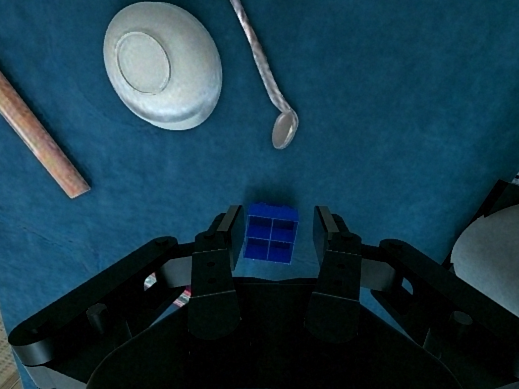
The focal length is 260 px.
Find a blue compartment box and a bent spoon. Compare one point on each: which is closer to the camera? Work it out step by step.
Blue compartment box: at (268, 229), depth ≈ 35.8 cm
Bent spoon: at (289, 117), depth ≈ 31.3 cm
Depths: 31.3 < 35.8
Closer to the camera: bent spoon
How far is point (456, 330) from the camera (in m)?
0.070
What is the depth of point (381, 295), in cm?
10.8
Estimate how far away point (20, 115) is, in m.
0.305
